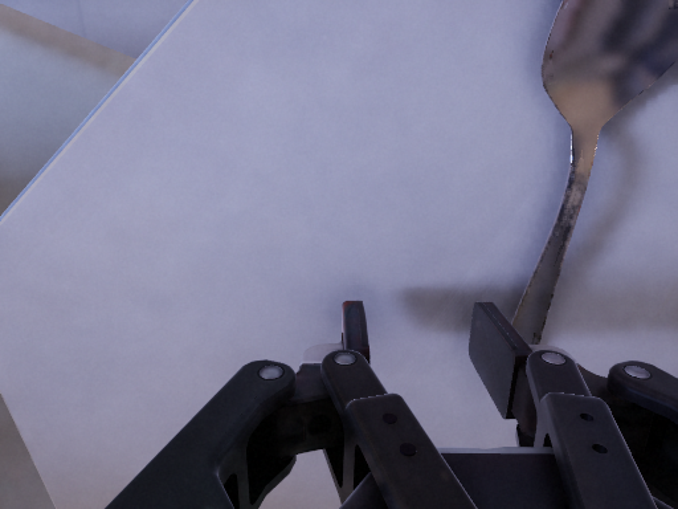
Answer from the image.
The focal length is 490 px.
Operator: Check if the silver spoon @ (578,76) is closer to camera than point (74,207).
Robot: yes
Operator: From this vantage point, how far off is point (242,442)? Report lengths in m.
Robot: 0.099 m
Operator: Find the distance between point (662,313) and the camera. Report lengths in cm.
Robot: 18.1 cm
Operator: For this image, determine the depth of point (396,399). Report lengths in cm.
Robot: 10.0 cm
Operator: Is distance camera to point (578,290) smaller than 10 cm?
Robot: no
